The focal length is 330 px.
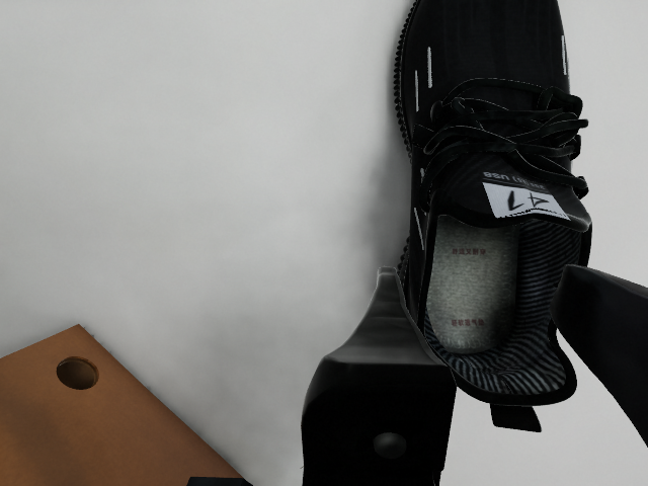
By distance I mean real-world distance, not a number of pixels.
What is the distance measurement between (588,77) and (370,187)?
0.159m

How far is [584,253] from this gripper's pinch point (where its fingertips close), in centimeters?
7.5

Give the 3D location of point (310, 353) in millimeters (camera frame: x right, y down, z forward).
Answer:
(-10, 85, 252)

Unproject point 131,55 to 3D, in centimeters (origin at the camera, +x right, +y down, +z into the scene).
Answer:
(-13.9, -13.5, 23.7)

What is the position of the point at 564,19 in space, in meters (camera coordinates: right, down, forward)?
(0.156, -0.145, 0.215)

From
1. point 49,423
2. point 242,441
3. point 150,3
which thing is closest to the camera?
point 49,423

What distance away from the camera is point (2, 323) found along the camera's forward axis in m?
0.268

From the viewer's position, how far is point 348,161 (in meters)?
0.234

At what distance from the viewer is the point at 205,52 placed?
0.233m

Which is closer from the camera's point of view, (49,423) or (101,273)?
(49,423)

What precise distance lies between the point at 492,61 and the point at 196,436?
323 mm

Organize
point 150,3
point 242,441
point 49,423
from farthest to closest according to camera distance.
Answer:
1. point 242,441
2. point 150,3
3. point 49,423

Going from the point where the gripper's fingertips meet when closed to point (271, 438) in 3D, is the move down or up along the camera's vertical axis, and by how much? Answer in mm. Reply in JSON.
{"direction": "down", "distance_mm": 139}

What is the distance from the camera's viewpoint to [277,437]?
10.29 inches

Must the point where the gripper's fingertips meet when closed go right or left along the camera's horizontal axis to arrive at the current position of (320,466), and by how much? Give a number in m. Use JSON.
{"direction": "left", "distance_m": 0.055}

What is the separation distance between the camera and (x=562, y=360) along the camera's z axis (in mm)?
152

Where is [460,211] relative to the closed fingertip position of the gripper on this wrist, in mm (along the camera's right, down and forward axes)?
(3, -29, 18)

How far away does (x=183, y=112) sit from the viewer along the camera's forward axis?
23.9 cm

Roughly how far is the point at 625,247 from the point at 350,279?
19.0cm

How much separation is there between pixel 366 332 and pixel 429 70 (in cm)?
16.6

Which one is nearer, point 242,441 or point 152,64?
point 152,64

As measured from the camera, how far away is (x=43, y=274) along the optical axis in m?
0.261

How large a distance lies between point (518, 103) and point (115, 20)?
0.887 feet

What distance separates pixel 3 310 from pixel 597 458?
0.474m

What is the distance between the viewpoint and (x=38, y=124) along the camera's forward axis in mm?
248

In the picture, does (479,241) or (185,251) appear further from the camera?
(185,251)

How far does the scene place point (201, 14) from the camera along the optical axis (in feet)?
0.757
